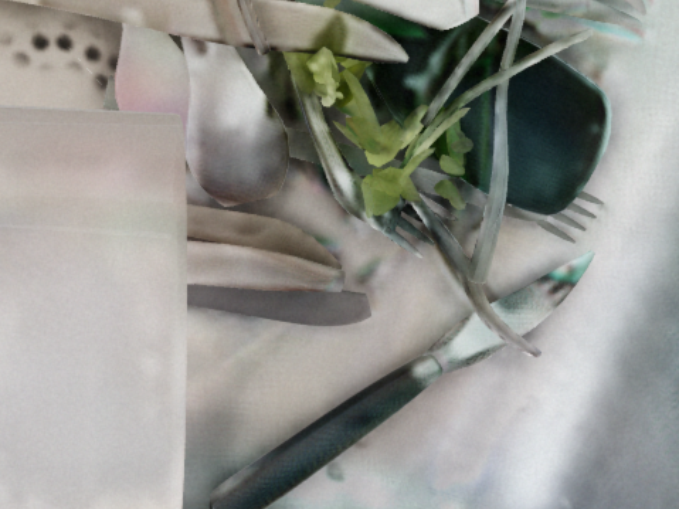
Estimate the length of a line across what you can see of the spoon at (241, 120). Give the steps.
Physical size ≈ 3.0 cm
Opposite edges: (187, 122), (280, 119)
Size in pixels = √((280 - 187)² + (122 - 119)²) = 93 px
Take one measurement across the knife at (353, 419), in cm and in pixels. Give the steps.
Physical size ≈ 1.7 cm
Opposite edges: (341, 401), (365, 436)
Size in pixels = √((365 - 341)² + (436 - 401)²) = 42 px
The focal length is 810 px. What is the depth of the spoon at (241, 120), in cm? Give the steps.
Distance from the camera = focal length · physical size / size in pixels = 810 · 3.0 / 93 = 26.1 cm
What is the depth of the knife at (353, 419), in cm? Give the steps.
Distance from the camera = focal length · physical size / size in pixels = 810 · 1.7 / 42 = 32.8 cm
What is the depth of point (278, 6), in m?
0.25
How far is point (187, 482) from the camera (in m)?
0.31
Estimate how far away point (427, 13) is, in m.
0.27
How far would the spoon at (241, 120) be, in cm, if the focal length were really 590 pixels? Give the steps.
Distance from the camera = focal length · physical size / size in pixels = 590 · 3.0 / 93 = 19.0 cm
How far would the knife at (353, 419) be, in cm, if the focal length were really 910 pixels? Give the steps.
Distance from the camera = focal length · physical size / size in pixels = 910 · 1.7 / 42 = 36.8 cm
